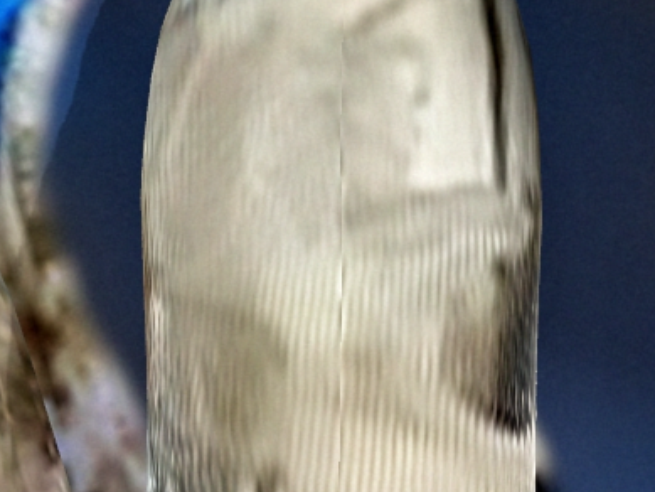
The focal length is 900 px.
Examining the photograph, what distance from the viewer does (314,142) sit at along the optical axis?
0.143 meters

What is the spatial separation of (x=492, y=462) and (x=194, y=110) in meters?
0.078

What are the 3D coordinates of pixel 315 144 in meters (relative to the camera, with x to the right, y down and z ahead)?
(-0.002, -0.016, 0.143)

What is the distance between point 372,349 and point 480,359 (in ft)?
0.052

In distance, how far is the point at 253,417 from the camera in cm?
11.4

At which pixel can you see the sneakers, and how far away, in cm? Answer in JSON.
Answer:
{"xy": [276, 457], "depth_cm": 11.1}

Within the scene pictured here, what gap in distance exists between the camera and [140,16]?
0.212 m

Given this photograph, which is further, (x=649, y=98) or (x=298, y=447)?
(x=649, y=98)

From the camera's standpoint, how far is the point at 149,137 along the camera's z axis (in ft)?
0.545

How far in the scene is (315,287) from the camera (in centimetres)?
12.5

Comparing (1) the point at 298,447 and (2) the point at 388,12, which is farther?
(2) the point at 388,12

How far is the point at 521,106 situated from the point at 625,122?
0.166ft

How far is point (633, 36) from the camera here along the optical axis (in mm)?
209

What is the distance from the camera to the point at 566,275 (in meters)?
0.197

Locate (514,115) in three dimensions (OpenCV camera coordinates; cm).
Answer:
(3.3, -2.3, 16.1)

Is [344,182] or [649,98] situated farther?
[649,98]

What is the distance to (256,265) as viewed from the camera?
0.128m

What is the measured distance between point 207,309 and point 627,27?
0.132 metres
